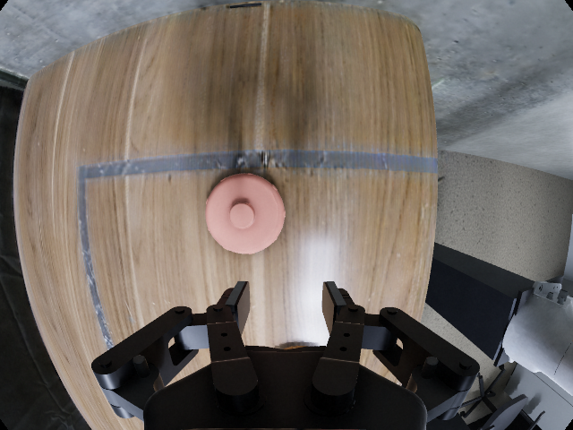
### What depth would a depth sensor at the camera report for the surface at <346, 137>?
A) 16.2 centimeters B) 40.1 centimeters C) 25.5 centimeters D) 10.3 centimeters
C

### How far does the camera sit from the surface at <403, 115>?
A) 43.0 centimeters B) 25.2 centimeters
B

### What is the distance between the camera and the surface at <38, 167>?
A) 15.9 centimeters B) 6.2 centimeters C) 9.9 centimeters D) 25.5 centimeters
D

